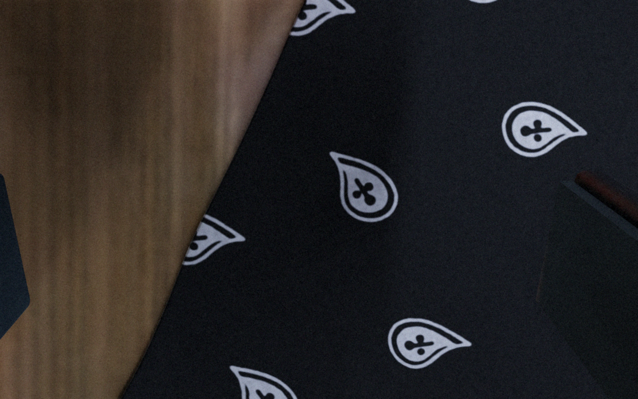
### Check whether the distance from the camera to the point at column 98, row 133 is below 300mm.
yes

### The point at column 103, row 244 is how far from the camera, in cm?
14.6cm

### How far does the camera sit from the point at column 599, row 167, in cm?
15.0cm

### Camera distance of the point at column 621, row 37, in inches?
5.8in

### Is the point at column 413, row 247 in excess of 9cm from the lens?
yes

